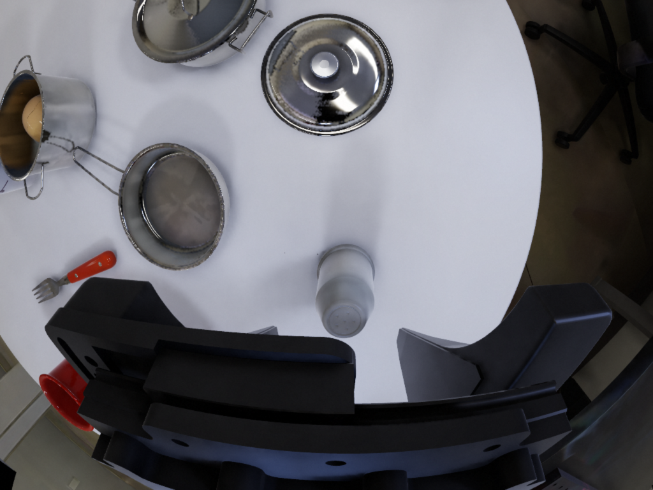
Input: What's the distance from my viewpoint to the silver lid seen at (328, 60)? Reply in plain English.
Output: The distance between the lens and the silver lid seen at (328, 60) is 6.7 in.
Input: What's the distance from my viewpoint to the tall silver pot seen at (66, 106)? Reply in plain English.
Output: The distance between the lens and the tall silver pot seen at (66, 106) is 6.5 in.
Input: What's the distance from my viewpoint to the office chair seen at (615, 80)? Reply in plain English.
Output: The distance between the lens and the office chair seen at (615, 80) is 23.1 in.
Input: What's the distance from my viewpoint to the shallow silver pot seen at (256, 18)? Reply in plain English.
Output: The distance between the lens and the shallow silver pot seen at (256, 18) is 6.4 in.
Input: What's the distance from my viewpoint to the fork seen at (90, 267)? Reply in plain English.
Output: The distance between the lens and the fork seen at (90, 267) is 9.5 in.
Input: What's the distance from my viewpoint to the grey shaker seen at (340, 312)? Reply in plain English.
Output: The distance between the lens and the grey shaker seen at (340, 312) is 6.6 in.
Input: From this vantage point, how far off is point (372, 395)? Reply in plain English.
Output: The camera's distance to point (372, 395) comes out to 11.1 in.
